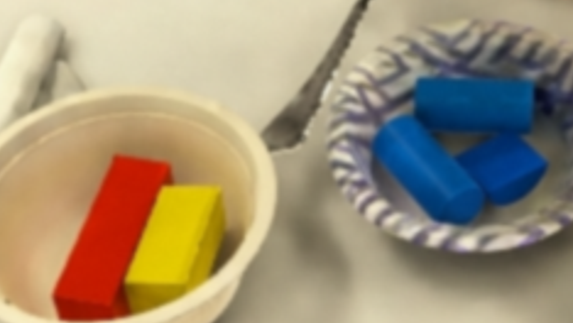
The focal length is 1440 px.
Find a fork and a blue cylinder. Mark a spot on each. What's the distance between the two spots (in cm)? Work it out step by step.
Fork: pixel (302, 113), depth ≈ 73.5 cm
Blue cylinder: pixel (459, 192), depth ≈ 69.1 cm
Offset across the image ≈ 8.6 cm
Depth offset = 73.5 − 69.1 = 4.4 cm
Straight-line distance = √(offset across the image² + depth offset²) = √(8.6² + 4.4²) = 9.7 cm
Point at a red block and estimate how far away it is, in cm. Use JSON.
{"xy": [123, 189], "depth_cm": 69.9}
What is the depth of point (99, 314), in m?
0.663
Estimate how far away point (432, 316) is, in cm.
68.3
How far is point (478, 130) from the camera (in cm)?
73.8
